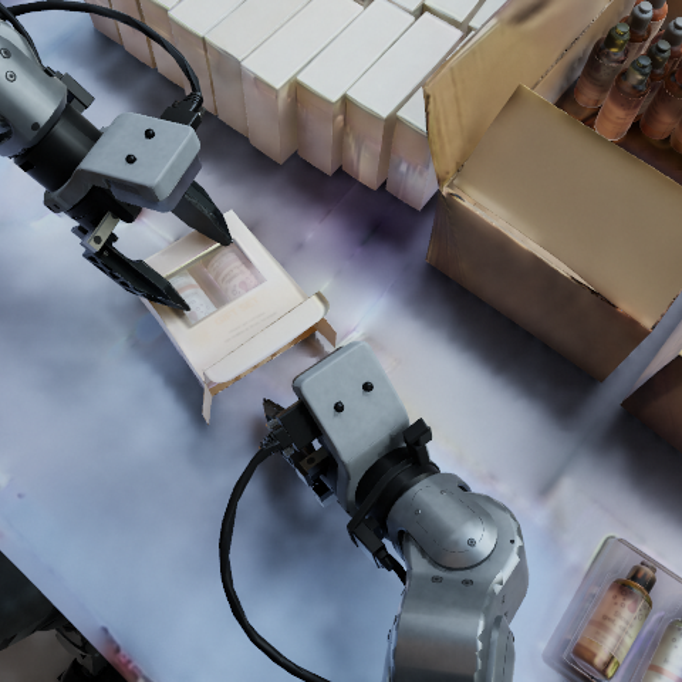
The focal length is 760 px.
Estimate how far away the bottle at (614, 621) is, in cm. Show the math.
Real span ≈ 6.2 cm
Endpoints: (587, 671), (637, 583)
Span in the image = √((637 − 587)² + (671 − 583)²) = 101 px
Depth = focal length × real span / span in the image = 760 × 6.2 / 101 = 46.7 cm
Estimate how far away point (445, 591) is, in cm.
36.8
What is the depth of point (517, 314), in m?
0.564
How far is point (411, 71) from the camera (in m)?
0.555
